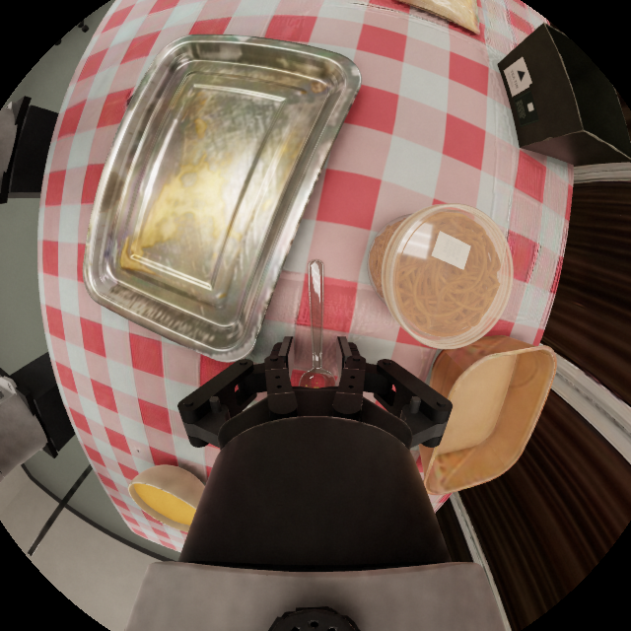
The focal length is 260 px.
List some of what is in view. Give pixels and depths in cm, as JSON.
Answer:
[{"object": "spoon", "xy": [313, 268], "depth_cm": 18.5}, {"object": "silver metal tray", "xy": [224, 197], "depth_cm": 17.2}, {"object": "thin black pole", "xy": [79, 483], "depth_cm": 54.3}, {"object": "black open box", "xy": [535, 127], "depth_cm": 11.9}]

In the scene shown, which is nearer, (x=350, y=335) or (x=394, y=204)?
(x=394, y=204)

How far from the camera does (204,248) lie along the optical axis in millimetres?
184

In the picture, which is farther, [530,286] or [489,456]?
[489,456]

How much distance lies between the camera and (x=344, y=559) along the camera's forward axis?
30 millimetres

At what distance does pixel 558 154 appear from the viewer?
0.134m

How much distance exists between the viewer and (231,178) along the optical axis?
0.168m

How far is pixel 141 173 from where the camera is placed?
0.162 metres

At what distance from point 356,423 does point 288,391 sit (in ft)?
0.174

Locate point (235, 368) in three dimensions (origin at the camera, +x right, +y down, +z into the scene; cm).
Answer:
(-4.7, 3.1, 14.5)

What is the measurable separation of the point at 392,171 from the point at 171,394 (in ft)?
0.931

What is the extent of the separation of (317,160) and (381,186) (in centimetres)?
5.2

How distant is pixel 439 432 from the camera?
0.352 feet

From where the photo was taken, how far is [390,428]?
3.85 inches

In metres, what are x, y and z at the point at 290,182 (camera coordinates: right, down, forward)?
(-0.018, -0.094, 0.167)

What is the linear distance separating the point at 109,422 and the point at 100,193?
0.278 metres

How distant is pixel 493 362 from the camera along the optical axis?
0.684 feet
